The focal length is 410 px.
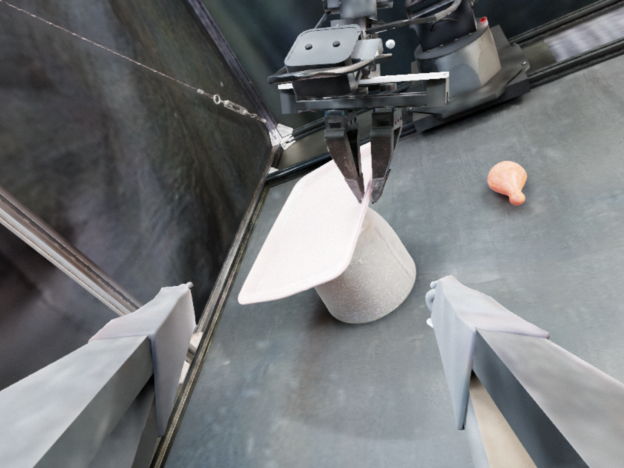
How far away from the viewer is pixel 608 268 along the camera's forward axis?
38.2cm

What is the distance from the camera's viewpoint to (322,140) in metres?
0.93

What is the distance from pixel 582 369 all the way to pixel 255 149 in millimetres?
907

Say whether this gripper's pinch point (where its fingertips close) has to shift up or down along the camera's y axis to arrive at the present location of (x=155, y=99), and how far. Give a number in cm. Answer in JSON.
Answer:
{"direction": "up", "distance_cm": 23.3}

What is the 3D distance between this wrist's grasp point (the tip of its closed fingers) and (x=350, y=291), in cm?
34.5

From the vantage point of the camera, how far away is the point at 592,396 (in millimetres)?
61

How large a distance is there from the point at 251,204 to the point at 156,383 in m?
0.74

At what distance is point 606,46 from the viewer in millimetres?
617

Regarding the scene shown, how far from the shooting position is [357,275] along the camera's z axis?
17.47 inches

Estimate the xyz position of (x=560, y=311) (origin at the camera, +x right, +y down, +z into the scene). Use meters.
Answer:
(0.233, 0.073, 0.376)

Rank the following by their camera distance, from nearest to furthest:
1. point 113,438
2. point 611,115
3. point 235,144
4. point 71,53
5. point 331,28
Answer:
point 113,438, point 331,28, point 611,115, point 71,53, point 235,144

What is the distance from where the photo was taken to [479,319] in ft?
0.28

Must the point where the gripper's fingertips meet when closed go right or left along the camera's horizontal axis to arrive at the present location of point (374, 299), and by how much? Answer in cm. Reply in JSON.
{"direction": "right", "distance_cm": 7.0}

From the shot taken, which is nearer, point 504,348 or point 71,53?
point 504,348

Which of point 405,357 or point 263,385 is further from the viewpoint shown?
point 263,385

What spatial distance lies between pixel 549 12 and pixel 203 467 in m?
0.99

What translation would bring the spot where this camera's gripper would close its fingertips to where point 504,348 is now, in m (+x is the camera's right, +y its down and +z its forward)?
(0.035, 0.006, -0.040)

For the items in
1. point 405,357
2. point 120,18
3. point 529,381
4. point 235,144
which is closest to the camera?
point 529,381

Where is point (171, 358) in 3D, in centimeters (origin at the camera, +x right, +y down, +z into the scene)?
(-3.2, 2.9, 9.7)

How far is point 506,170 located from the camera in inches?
19.75

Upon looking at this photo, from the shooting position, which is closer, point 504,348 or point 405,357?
point 504,348

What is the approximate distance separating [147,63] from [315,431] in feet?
2.01

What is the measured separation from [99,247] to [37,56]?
0.795 feet

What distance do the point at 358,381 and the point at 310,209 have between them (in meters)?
0.20

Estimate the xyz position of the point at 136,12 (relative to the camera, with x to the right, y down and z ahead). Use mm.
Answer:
(-295, -375, 717)

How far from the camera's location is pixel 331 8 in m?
0.33

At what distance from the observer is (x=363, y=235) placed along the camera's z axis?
1.444 ft
